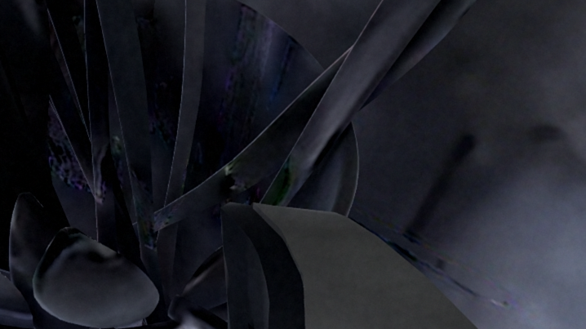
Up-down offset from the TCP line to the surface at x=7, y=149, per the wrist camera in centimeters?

up 1.1 centimetres

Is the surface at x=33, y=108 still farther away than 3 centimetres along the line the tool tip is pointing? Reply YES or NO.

YES

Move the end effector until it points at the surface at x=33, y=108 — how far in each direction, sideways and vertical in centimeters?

left 1.8 centimetres, up 0.2 centimetres

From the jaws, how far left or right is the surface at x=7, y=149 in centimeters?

left 1.5 centimetres

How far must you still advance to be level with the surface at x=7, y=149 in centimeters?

about 3.2 centimetres

